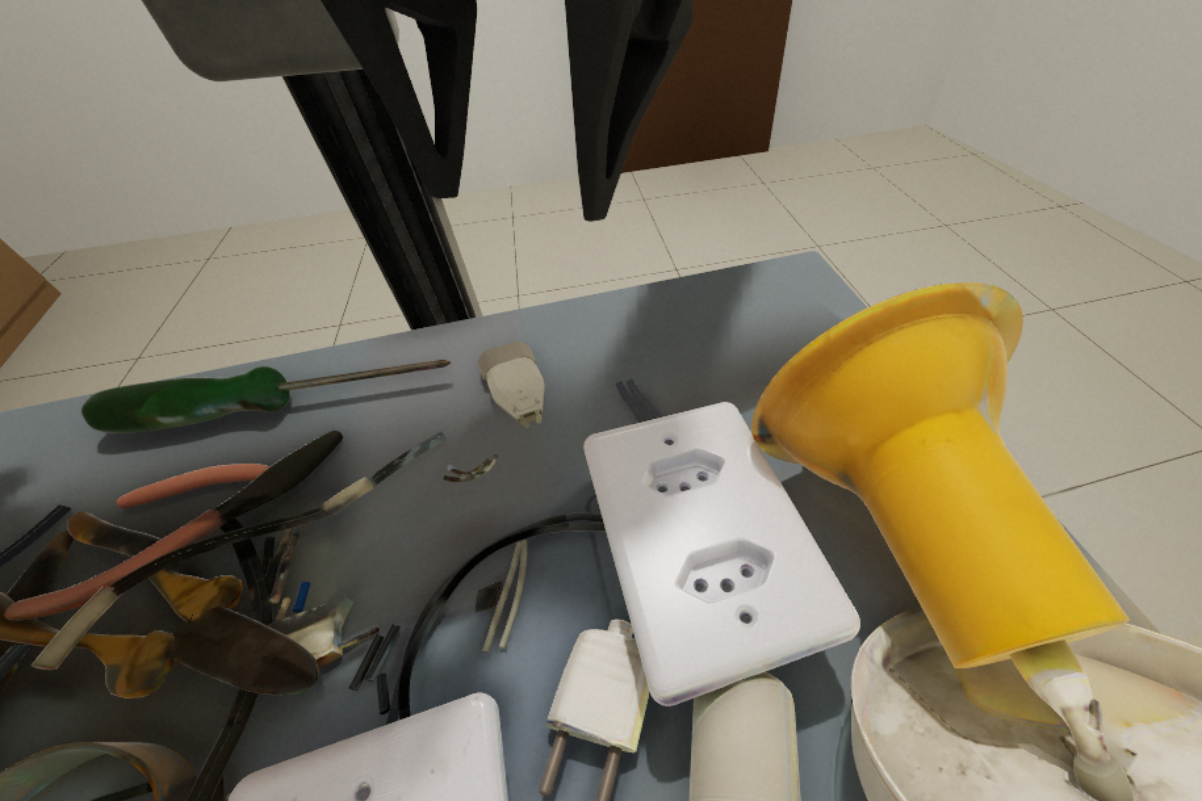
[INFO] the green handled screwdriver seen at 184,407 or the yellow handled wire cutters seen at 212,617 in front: The yellow handled wire cutters
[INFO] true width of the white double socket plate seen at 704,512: 3 inches
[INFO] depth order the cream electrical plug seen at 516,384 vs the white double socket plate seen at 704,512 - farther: The cream electrical plug
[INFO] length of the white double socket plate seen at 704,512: 5 inches
